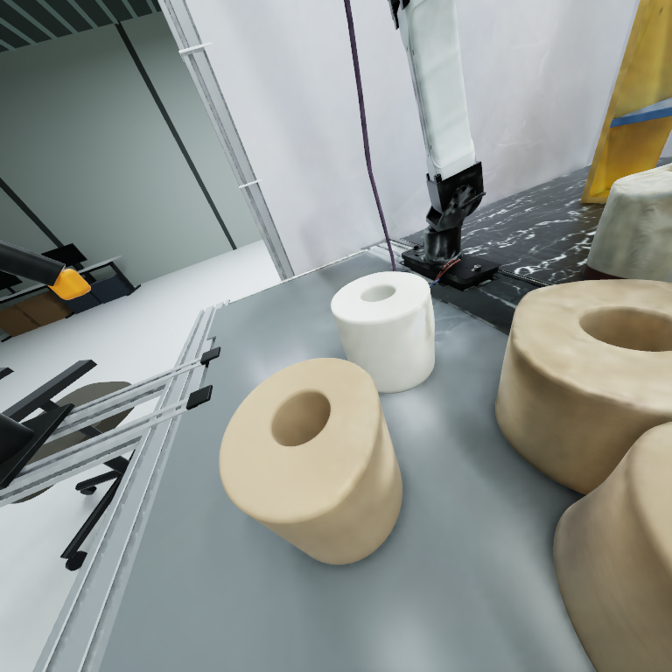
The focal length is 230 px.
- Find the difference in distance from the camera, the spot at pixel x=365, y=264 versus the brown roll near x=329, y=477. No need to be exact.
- Approximately 49 centimeters
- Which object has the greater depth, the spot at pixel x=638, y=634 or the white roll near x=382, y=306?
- The white roll near x=382, y=306
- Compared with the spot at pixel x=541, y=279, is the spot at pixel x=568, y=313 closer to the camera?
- Yep
